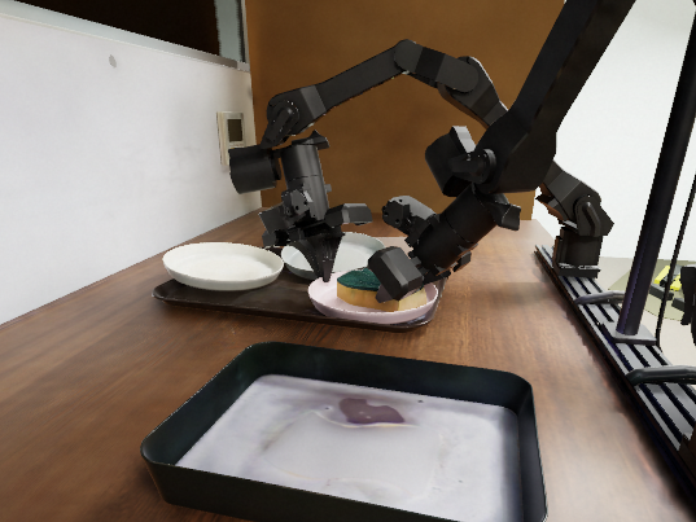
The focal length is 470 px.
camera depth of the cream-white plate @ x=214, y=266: 81 centimetres
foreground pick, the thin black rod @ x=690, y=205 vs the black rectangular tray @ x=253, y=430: the black rectangular tray
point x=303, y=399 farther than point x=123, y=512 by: 11 centimetres
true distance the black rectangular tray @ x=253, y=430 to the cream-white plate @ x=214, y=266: 47 centimetres
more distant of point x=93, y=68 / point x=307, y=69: point x=307, y=69
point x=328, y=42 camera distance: 127 centimetres
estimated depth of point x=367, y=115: 130 centimetres
